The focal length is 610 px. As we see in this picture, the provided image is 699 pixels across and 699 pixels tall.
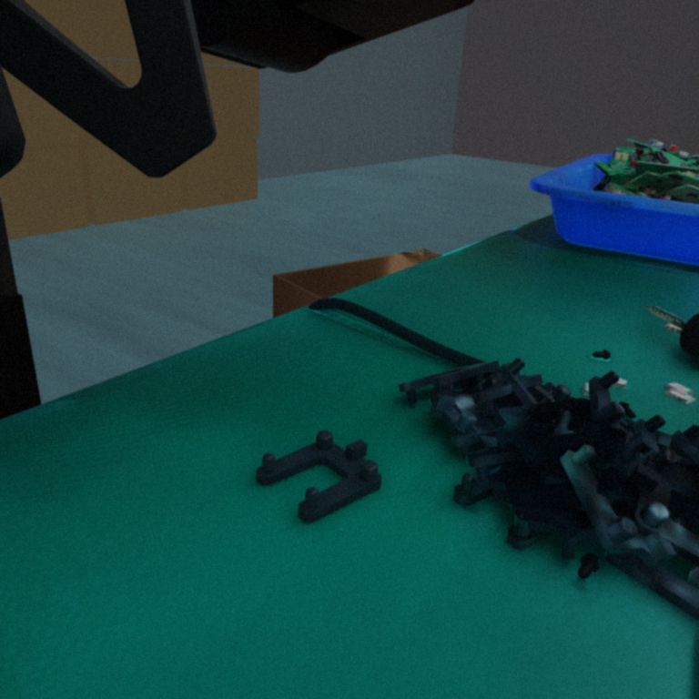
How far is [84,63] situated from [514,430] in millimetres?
116

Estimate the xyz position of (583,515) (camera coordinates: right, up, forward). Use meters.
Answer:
(0.050, -0.035, 0.129)

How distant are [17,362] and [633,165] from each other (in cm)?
58.3

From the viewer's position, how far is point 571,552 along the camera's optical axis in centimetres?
12.5

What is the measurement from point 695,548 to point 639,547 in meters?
0.011

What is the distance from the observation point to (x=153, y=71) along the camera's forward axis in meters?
0.105

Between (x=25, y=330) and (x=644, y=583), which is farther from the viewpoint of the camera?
(x=25, y=330)

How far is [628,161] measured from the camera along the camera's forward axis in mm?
517

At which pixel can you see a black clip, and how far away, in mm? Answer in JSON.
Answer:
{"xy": [438, 379], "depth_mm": 169}

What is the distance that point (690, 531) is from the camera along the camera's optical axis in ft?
0.412

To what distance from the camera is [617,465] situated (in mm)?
142

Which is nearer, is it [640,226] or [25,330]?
[640,226]

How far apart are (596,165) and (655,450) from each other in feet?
1.350

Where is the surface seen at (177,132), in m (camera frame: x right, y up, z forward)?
(-0.031, 0.039, 0.109)

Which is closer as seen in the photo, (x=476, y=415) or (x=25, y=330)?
(x=476, y=415)

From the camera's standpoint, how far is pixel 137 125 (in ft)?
0.356

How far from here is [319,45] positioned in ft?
1.368

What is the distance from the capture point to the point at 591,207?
361 millimetres
